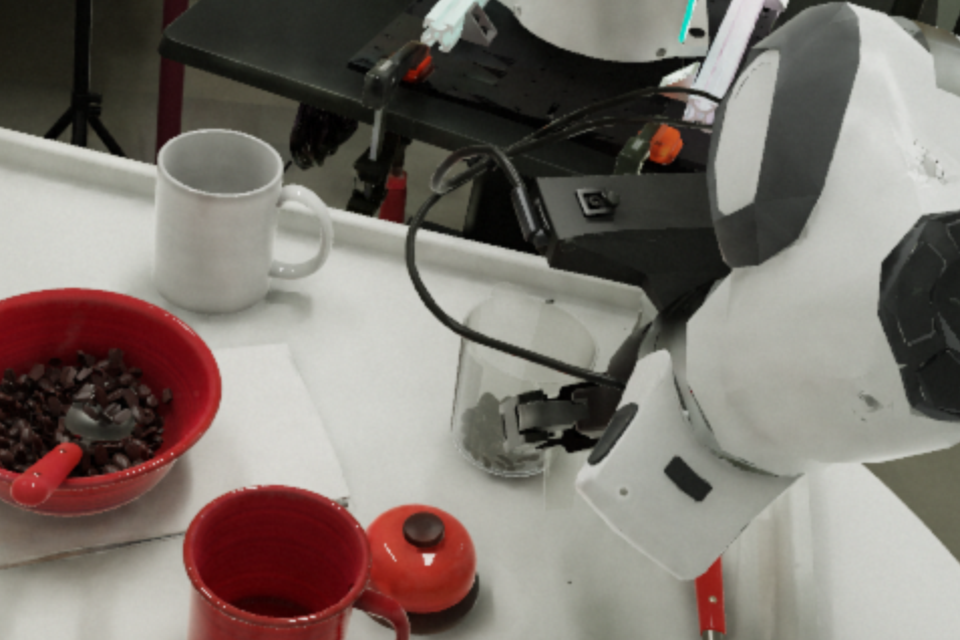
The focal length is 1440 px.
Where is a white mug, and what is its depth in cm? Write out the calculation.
Position in the image: (244, 174)
Opposite edges: (239, 311), (247, 134)
Size in the image = √((247 - 239)² + (311 - 134)²) = 177 px
Actual size ≈ 11.9 cm
Depth = focal length · actual size / size in the image = 1440 · 11.9 / 177 = 96.8 cm
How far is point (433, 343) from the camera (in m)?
0.97
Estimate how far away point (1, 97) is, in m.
2.53
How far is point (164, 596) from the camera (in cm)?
76.1
